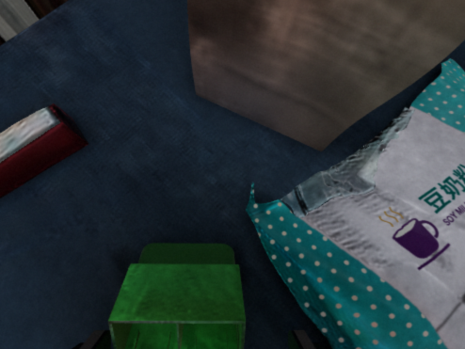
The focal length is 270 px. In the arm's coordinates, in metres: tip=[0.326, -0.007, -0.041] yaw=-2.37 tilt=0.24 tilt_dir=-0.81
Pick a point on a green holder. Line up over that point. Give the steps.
Green holder: at (155, 336)
Spot straight below the gripper: (201, 334)
Gap right in the image ≈ -0.025 m
Gap up in the image ≈ 0.000 m
Image right, in the arm's axes = (cos(yaw), sin(yaw)) = (cos(-2.37), sin(-2.37)) = (-0.717, -0.697)
Image up, in the arm's axes = (-sin(yaw), cos(yaw)) = (0.697, -0.717)
Move = gap right × image right + gap up × image up = -0.025 × (-0.717, -0.697) + 0.000 × (0.697, -0.717) = (0.018, 0.017) m
Target = tip + move = (0.326, -0.007) + (0.018, 0.017) = (0.344, 0.010) m
Distance to move = √(0.018² + 0.017²) = 0.025 m
Lined up to begin with (within 0.02 m)? 0.025 ≥ 0.02, so no
